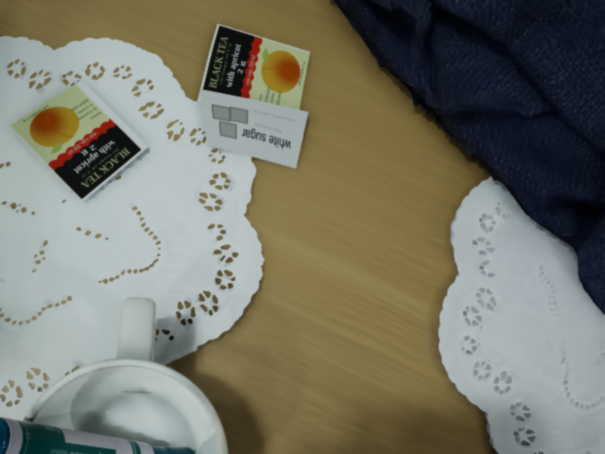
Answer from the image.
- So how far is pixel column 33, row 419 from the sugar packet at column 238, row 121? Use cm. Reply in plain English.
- Around 22.0 centimetres, point to point.
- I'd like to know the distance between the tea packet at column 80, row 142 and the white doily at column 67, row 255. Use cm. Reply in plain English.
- roughly 7.0 centimetres
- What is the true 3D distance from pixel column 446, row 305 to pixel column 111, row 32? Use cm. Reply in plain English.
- I'd say 27.8 centimetres.
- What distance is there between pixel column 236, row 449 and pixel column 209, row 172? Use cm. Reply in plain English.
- Estimated: 16.8 centimetres.
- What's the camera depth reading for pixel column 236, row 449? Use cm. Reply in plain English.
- About 41.7 centimetres.
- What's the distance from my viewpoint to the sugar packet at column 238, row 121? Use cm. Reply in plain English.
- The depth is 46.0 centimetres.
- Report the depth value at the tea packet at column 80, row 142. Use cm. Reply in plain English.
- Around 44.1 centimetres.
